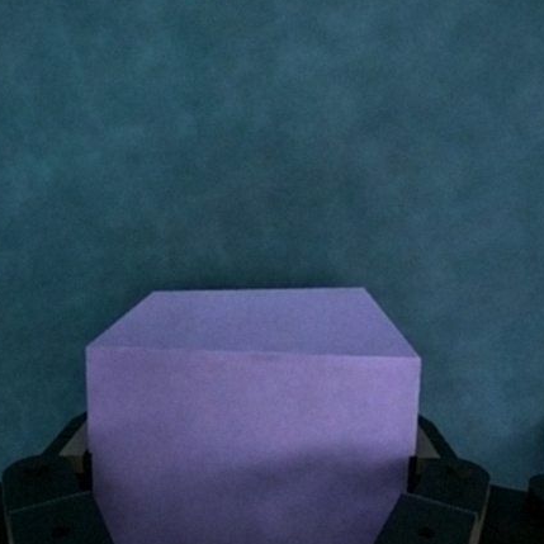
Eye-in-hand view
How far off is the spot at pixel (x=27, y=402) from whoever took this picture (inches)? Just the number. 8.6
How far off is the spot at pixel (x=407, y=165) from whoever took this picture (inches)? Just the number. 8.0
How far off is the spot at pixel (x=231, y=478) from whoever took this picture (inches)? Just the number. 4.4
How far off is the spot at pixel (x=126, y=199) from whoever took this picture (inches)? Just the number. 8.1
